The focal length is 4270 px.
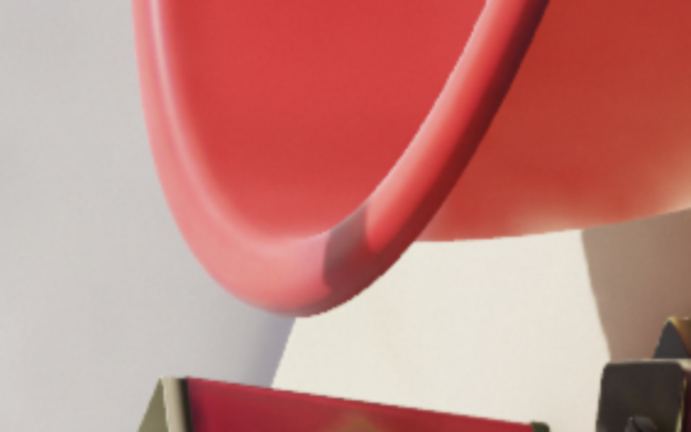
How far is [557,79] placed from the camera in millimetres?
1463

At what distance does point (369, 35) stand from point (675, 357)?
0.660 feet

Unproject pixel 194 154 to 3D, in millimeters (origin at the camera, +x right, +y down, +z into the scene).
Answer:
(-62, -25, 1743)

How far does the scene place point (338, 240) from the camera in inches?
60.22

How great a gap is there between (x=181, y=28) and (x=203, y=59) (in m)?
0.02

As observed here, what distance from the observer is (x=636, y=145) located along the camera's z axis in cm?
151.3

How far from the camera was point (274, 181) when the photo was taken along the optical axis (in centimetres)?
172.4

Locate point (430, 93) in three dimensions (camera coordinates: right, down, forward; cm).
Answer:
(3.6, -5.2, 180.5)

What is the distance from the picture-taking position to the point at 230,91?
5.865 ft

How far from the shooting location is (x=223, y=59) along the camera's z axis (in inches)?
71.03

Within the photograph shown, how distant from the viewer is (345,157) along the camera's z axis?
1.75 meters

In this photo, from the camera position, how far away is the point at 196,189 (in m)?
1.72

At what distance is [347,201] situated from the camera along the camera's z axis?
1.71 metres

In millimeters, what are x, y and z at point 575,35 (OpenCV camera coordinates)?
(78, -61, 1445)
